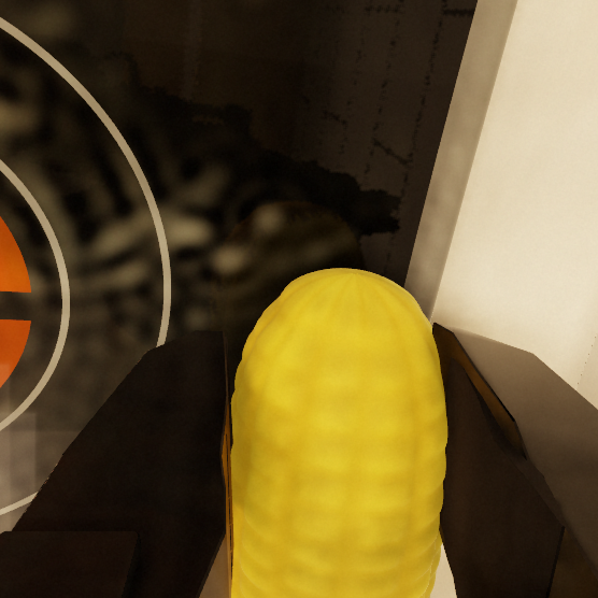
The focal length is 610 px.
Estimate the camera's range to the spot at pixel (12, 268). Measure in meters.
0.087 meters
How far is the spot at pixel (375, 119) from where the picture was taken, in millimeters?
89 millimeters
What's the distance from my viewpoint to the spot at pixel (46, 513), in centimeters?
5.4 centimeters
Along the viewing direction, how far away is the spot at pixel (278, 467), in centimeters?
7.5 centimeters
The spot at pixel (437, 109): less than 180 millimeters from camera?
Yep
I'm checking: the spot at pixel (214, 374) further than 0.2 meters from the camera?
Nope
